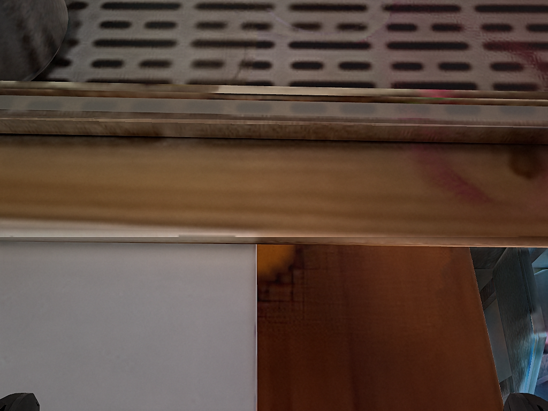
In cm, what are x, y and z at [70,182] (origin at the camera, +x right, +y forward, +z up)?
(-8.8, 24.7, 1.0)

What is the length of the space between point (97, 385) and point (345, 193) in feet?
0.410

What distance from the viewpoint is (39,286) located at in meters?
0.232

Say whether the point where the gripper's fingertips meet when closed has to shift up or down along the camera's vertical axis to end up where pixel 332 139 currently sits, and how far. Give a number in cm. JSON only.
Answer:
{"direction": "up", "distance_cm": 5.7}

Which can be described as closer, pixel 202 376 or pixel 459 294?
pixel 202 376

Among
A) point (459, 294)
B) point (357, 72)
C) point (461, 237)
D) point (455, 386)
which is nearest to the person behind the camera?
point (461, 237)

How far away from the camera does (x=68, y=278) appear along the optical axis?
0.766 ft

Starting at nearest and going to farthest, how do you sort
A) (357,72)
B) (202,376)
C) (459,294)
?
(202,376), (357,72), (459,294)

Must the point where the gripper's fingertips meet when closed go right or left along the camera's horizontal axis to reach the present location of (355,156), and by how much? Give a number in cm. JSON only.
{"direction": "right", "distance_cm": 3.7}

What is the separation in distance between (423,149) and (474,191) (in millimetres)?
30

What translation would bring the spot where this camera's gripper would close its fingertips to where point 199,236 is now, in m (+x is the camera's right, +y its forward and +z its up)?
(-0.031, 0.108, 0.014)

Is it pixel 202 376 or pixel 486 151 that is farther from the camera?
pixel 486 151

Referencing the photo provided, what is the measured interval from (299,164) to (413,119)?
53mm

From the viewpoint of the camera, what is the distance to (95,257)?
0.238 m

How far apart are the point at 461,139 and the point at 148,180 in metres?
0.139

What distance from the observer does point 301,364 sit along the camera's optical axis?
20.56 inches

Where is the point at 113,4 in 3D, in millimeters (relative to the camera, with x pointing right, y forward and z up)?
(-79, 280, 99)

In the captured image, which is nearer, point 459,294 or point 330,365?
point 330,365

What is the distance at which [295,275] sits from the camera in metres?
0.565

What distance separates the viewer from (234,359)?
0.218 metres

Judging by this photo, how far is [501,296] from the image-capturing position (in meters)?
0.863

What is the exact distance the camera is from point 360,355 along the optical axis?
20.72 inches

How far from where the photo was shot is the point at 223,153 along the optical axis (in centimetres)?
25.5

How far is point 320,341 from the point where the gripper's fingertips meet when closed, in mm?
419

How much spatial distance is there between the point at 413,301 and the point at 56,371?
1.319 ft

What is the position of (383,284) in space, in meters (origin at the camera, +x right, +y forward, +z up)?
(0.108, 0.560, -0.078)

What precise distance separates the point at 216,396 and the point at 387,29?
0.183 metres
